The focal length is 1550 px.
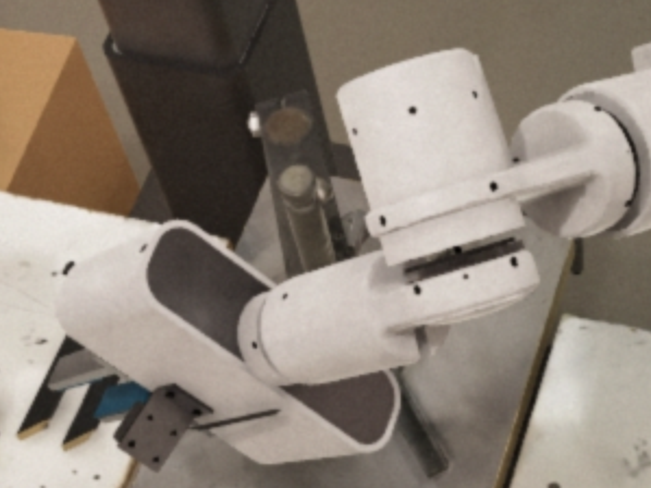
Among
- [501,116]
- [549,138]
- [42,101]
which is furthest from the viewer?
[501,116]

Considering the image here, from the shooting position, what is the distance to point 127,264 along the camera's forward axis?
0.726 metres

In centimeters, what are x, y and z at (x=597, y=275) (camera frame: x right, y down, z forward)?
(38.1, 4.4, 218.8)

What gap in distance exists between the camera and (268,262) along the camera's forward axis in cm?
119.4

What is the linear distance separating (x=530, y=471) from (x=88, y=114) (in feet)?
3.716

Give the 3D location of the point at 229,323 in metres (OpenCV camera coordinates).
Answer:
(-0.046, 0.038, 0.738)

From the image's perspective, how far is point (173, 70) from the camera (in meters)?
1.364

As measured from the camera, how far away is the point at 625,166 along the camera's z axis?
2.203 feet

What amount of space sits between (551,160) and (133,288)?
0.202 m

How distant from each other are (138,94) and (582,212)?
79.9cm

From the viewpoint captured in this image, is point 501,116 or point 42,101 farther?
point 501,116

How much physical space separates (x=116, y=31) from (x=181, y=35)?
0.067m

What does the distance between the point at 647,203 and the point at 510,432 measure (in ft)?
1.401

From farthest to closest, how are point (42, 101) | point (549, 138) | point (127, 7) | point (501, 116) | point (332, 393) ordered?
point (501, 116) > point (42, 101) > point (127, 7) > point (332, 393) > point (549, 138)

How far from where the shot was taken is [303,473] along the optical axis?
42.95 inches

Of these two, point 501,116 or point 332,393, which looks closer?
point 332,393

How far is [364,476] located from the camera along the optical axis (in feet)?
3.554

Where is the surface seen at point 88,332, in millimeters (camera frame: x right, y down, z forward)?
(-118, 44, 767)

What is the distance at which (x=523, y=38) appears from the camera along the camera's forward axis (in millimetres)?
2446

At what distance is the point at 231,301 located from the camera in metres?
0.741

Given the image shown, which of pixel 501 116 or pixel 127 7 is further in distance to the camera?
pixel 501 116

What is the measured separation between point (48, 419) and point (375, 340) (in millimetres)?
537

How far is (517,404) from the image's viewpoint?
1096 mm
